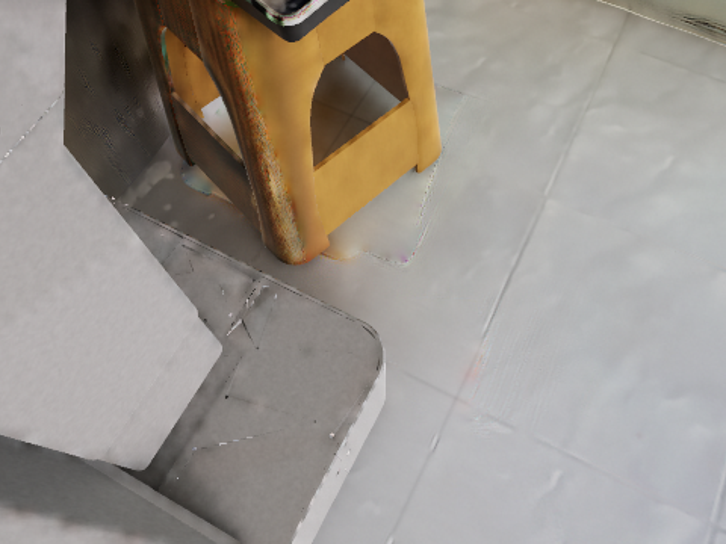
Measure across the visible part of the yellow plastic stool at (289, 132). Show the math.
Real size ≈ 45.8 cm
Opposite edges: (170, 132), (439, 132)
Size in the image = 439 − 170 = 269 px
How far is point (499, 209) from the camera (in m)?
1.06
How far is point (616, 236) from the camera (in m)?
1.04
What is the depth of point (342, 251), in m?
1.03
